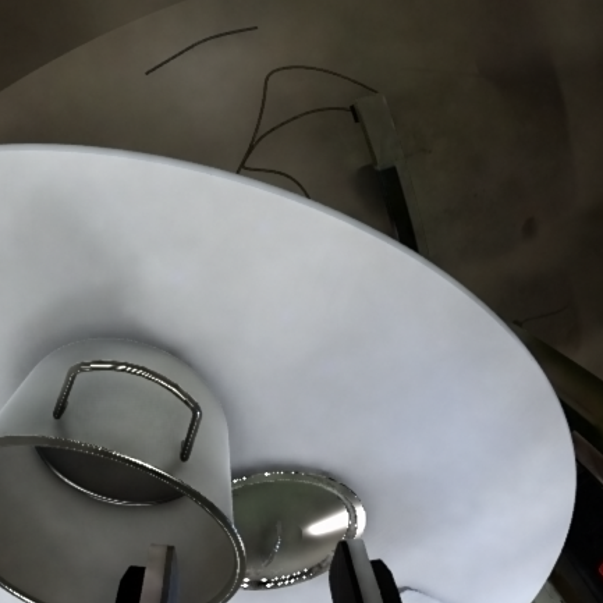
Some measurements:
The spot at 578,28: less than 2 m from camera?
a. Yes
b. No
a.
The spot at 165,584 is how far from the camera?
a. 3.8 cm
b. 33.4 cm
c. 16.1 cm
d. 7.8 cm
d.
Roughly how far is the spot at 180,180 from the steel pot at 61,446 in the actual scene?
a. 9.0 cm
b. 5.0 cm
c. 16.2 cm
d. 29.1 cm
a.
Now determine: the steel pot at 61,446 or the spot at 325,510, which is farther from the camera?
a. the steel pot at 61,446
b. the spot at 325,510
b.
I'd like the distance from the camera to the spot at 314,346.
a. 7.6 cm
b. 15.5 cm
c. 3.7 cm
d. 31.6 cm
b.
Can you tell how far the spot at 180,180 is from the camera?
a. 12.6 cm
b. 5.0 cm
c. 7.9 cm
a.
